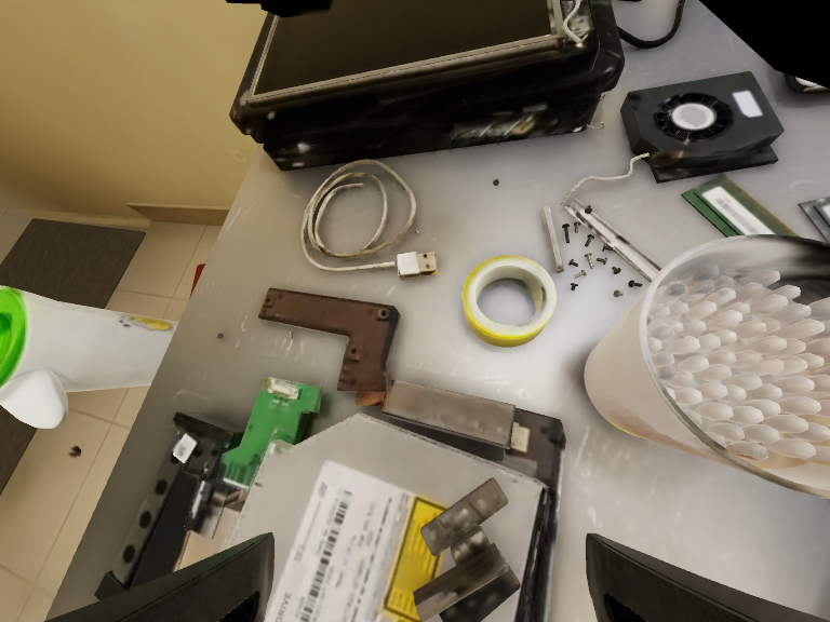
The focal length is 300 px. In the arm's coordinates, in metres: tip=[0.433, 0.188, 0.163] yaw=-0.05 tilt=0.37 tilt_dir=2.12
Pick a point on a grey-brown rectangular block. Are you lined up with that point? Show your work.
Grey-brown rectangular block: at (479, 423)
Going straight down, the gripper lands at: (451, 499)
Error right in the picture: about 0.014 m
Error up in the picture: about 0.033 m
Picture right, in the arm's axes = (cos(yaw), sin(yaw)) = (cos(-0.05), sin(-0.05)) = (0.999, -0.050)
Picture up, in the arm's axes = (-sin(yaw), cos(yaw)) = (0.050, 0.999)
Move = error right * picture right + error up * picture up = 0.014 * (0.999, -0.050) + 0.033 * (0.050, 0.999) = (0.016, 0.032) m
New position = tip + move = (0.433, 0.188) + (0.016, 0.032) = (0.449, 0.220) m
Length of the move = sqrt(0.016^2 + 0.032^2) = 0.036 m
Lined up (within 0.02 m)? 0.036 >= 0.02, so no
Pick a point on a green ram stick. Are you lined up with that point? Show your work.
Green ram stick: at (713, 206)
Going straight down, the gripper lands at: (451, 499)
Error right in the picture: about 0.156 m
Error up in the picture: about 0.151 m
Picture right, in the arm's axes = (cos(yaw), sin(yaw)) = (cos(-0.05), sin(-0.05)) = (0.999, -0.050)
Picture up, in the arm's axes = (-sin(yaw), cos(yaw)) = (0.050, 0.999)
Move = error right * picture right + error up * picture up = 0.156 * (0.999, -0.050) + 0.151 * (0.050, 0.999) = (0.163, 0.143) m
New position = tip + move = (0.433, 0.188) + (0.163, 0.143) = (0.596, 0.331) m
Length of the move = sqrt(0.163^2 + 0.143^2) = 0.217 m
Lined up (within 0.02 m)? 0.217 >= 0.02, so no
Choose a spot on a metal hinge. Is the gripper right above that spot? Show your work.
Metal hinge: at (468, 593)
Going straight down, the gripper lands at: (451, 499)
Error right in the picture: about 0.006 m
Error up in the picture: about -0.031 m
Picture right, in the arm's axes = (cos(yaw), sin(yaw)) = (cos(-0.05), sin(-0.05)) = (0.999, -0.050)
Picture up, in the arm's axes = (-sin(yaw), cos(yaw)) = (0.050, 0.999)
Move = error right * picture right + error up * picture up = 0.006 * (0.999, -0.050) + (-0.031) * (0.050, 0.999) = (0.004, -0.031) m
New position = tip + move = (0.433, 0.188) + (0.004, -0.031) = (0.437, 0.157) m
Length of the move = sqrt(0.004^2 + (-0.031)^2) = 0.031 m
Lined up (within 0.02 m)? 0.031 >= 0.02, so no
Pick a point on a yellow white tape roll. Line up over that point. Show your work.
Yellow white tape roll: at (535, 283)
Going straight down, the gripper lands at: (451, 499)
Error right in the picture: about 0.050 m
Error up in the picture: about 0.105 m
Picture right, in the arm's axes = (cos(yaw), sin(yaw)) = (cos(-0.05), sin(-0.05)) = (0.999, -0.050)
Picture up, in the arm's axes = (-sin(yaw), cos(yaw)) = (0.050, 0.999)
Move = error right * picture right + error up * picture up = 0.050 * (0.999, -0.050) + 0.105 * (0.050, 0.999) = (0.055, 0.102) m
New position = tip + move = (0.433, 0.188) + (0.055, 0.102) = (0.488, 0.290) m
Length of the move = sqrt(0.055^2 + 0.102^2) = 0.116 m
Lined up already (within 0.02 m)? 0.116 >= 0.02, so no
